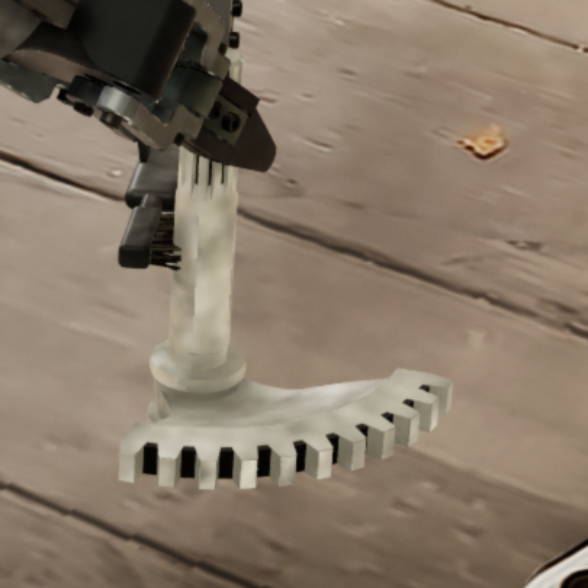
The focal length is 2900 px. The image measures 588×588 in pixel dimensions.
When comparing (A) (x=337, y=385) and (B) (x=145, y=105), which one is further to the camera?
(A) (x=337, y=385)

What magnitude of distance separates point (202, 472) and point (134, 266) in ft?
0.24

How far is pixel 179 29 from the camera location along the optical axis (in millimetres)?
697

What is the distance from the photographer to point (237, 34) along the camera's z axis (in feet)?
2.90

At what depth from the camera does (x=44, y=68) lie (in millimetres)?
735

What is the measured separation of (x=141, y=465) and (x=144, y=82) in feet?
0.40

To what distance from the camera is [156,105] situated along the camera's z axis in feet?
2.39

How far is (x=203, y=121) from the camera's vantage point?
76.4cm

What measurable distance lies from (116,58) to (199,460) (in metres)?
0.12

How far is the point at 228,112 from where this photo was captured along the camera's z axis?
2.527ft

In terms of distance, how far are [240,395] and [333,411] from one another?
48mm

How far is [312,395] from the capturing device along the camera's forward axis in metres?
0.81

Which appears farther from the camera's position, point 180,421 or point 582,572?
point 582,572

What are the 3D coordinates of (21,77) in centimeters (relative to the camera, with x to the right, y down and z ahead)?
(-7.1, -5.6, 75.5)

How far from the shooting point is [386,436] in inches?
30.80

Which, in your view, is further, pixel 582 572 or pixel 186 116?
pixel 582 572

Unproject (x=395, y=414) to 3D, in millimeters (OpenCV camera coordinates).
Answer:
(28, 33, 790)

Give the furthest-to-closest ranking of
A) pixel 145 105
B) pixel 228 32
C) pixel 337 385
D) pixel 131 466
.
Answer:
pixel 228 32
pixel 337 385
pixel 131 466
pixel 145 105

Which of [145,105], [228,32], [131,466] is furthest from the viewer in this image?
[228,32]

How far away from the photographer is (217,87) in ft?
2.44

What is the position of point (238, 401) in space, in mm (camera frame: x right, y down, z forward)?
(-16, 31, 825)

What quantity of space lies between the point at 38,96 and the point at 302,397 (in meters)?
0.12
